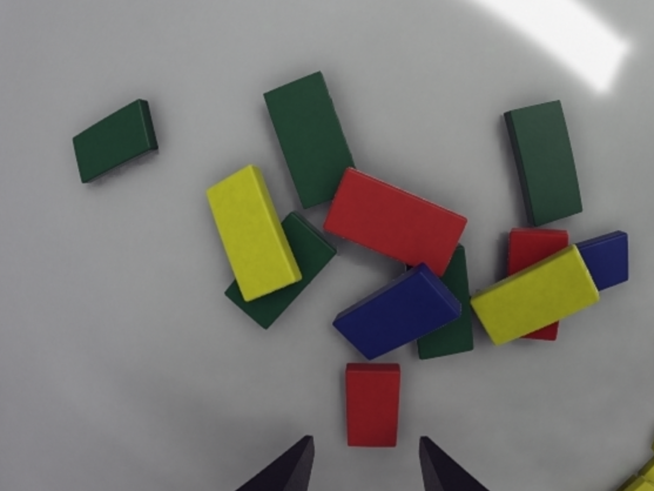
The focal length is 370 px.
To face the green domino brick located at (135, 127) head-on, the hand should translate 3.5 inches to the left and 4.5 inches up.
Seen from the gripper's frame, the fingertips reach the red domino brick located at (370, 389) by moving 0.1 inches to the right, 0.5 inches up and 0.7 inches forward.
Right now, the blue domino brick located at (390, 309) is 2.1 inches from the gripper tips.
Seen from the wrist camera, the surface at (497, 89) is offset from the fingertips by 1.9 inches to the right.
